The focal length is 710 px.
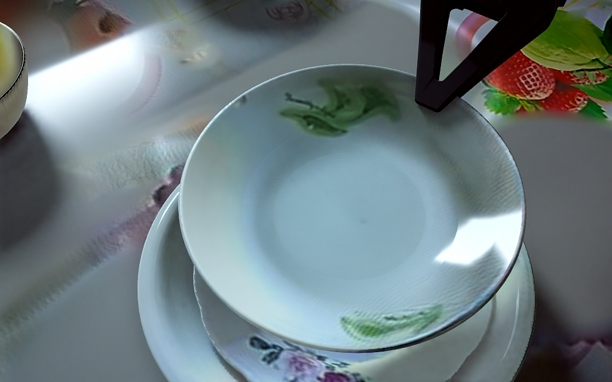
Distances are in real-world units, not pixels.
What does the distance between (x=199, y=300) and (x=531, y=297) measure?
173 mm

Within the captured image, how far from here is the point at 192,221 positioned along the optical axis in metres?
0.329

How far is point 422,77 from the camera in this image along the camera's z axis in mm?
368

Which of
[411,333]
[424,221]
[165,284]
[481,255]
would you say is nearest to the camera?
[411,333]

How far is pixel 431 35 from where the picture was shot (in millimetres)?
364

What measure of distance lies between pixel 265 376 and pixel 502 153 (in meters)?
0.161

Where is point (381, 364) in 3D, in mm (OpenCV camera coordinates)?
(38, 89, 362)

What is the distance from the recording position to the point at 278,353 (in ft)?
1.194

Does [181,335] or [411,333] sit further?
[181,335]

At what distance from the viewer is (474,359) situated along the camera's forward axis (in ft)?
1.173

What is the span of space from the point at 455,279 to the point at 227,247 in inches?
4.16

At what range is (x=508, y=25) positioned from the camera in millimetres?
345

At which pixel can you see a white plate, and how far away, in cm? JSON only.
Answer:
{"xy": [340, 230], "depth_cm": 34.9}

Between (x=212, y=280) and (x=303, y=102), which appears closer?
(x=212, y=280)

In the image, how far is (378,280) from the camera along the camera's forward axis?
1.087 feet

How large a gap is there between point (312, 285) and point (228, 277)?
40 millimetres

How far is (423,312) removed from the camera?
307 millimetres

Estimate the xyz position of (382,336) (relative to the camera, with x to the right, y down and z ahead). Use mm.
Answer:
(32, 61, 296)
